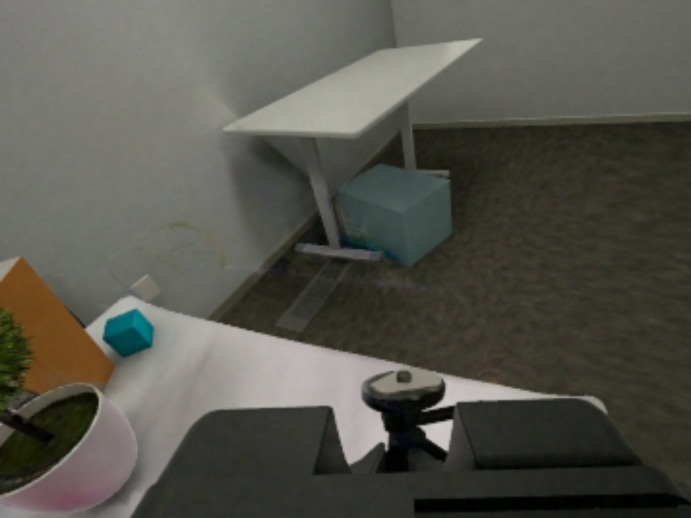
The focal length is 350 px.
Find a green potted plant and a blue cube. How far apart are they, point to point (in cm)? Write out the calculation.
Green potted plant: pixel (76, 451), depth ≈ 27.8 cm
Blue cube: pixel (119, 333), depth ≈ 45.0 cm
Gap in the image plane ≈ 11.4 cm
Depth gap = 45.0 - 27.8 = 17.2 cm
Distance = √(gap in the image plane² + depth gap²) = √(11.4² + 17.2²) = 20.6 cm
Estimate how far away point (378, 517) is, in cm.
3.5
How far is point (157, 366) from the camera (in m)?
0.448
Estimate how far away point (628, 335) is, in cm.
117.5
